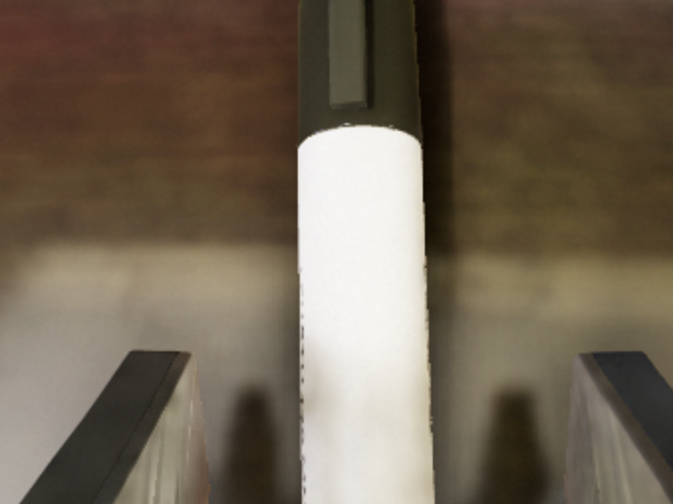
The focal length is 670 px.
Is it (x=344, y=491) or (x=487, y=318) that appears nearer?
(x=344, y=491)

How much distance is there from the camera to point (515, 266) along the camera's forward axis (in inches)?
4.10

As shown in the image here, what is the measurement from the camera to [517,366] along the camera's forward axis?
0.100 m

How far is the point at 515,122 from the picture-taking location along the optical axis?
0.110 m

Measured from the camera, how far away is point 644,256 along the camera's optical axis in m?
0.103

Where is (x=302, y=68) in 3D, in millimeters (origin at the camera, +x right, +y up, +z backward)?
(-5, 27, -97)

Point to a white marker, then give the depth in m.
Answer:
[376,499], 0.080 m

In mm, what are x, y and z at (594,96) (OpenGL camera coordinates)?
(44, 26, -111)

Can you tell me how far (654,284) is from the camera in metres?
0.102

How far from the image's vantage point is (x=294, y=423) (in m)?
0.100

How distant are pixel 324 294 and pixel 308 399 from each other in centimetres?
1.4

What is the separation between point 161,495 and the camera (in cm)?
6.2

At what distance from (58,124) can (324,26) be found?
0.165ft

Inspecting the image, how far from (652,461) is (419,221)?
0.046m

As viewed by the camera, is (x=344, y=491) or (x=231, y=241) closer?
(x=344, y=491)

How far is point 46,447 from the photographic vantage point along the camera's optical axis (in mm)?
101

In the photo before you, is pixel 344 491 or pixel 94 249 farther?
pixel 94 249
